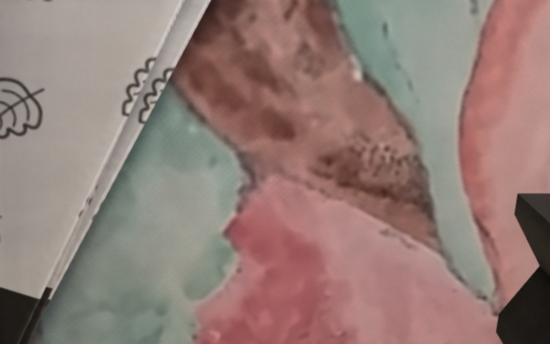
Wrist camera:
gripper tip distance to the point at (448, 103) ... 8.0 cm
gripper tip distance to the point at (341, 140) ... 6.3 cm
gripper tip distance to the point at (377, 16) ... 7.3 cm
